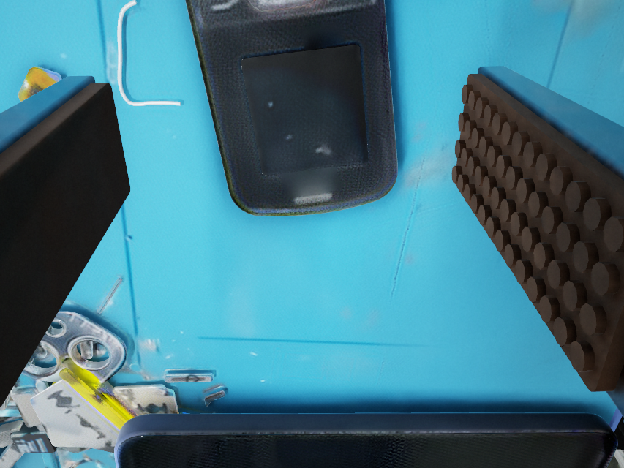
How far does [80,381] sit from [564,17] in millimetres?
178

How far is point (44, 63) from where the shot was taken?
0.14 meters

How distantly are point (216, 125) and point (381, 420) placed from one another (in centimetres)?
11.6

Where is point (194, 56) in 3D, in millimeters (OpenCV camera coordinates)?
(-30, -45, 138)

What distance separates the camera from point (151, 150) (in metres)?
0.15

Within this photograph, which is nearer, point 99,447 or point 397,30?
point 397,30

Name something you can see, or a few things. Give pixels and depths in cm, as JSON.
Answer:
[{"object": "grey thin strip", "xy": [198, 377], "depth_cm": 18.8}, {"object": "thin white bent rod", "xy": [119, 42], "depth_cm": 13.3}, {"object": "off-white flat fragment", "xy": [76, 404], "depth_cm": 18.4}]

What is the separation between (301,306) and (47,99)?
114mm

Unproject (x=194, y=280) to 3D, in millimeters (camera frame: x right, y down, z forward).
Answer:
(-37, 15, 172)

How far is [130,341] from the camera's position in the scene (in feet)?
0.60

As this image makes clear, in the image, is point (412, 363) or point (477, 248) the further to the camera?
point (412, 363)

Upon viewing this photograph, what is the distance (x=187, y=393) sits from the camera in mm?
195

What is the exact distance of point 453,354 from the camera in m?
0.19

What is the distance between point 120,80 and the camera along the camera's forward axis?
0.452 feet

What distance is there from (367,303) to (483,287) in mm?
37

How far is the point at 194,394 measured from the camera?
0.20 meters

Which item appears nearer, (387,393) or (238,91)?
(238,91)

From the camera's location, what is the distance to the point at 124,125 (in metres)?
0.15
